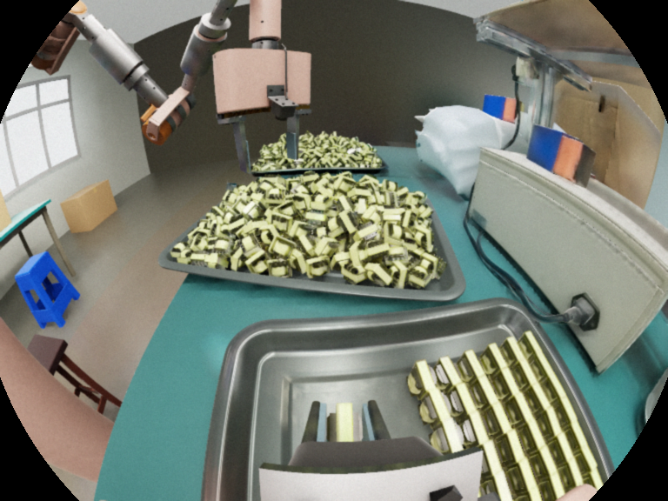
Estimate how far from the lens the wooden stool at (88, 380) is. Measure in meters. Just the number. -> 0.470
Which is farther out, the metal equipment box at (607, 288) or the point at (450, 130)? -> point at (450, 130)
Tell me the distance between the camera and the component at (430, 407). Measure in meters. Just the number. -> 0.133
